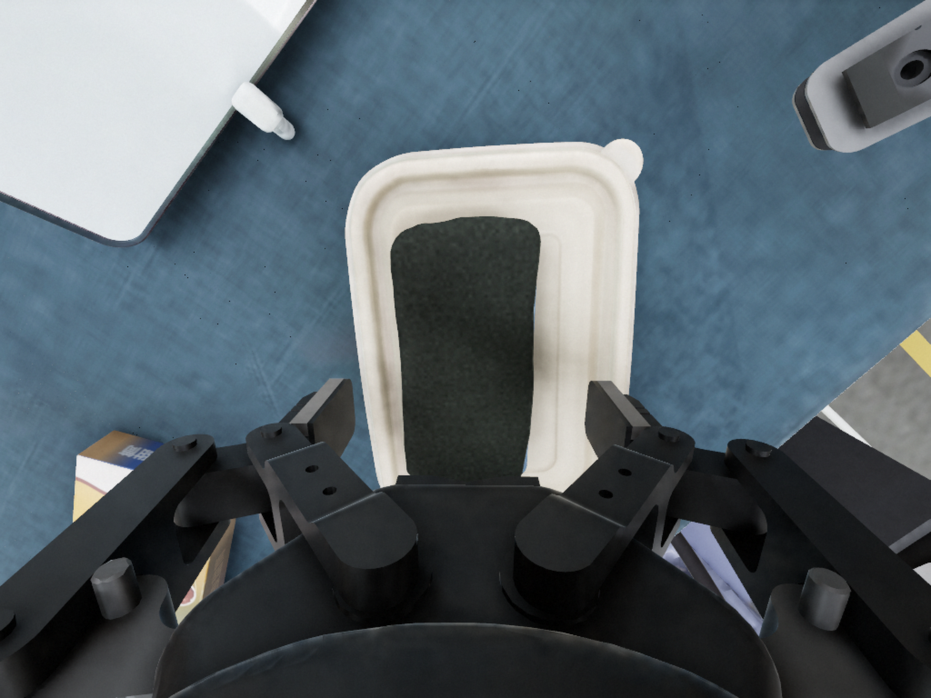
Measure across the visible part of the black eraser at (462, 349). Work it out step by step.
True size ≈ 5.4 cm
Edges: (399, 349), (533, 349)
Size in pixels = 533 - 399 = 134 px
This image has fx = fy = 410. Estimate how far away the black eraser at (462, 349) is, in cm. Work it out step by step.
Depth = focal length · true size / size in pixels = 410 · 5.4 / 134 = 16.5 cm
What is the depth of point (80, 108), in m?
0.162
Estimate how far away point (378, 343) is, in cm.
18.9
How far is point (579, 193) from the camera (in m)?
0.168
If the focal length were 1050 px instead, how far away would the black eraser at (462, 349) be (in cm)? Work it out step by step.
Depth = focal length · true size / size in pixels = 1050 · 5.4 / 134 = 42.3 cm
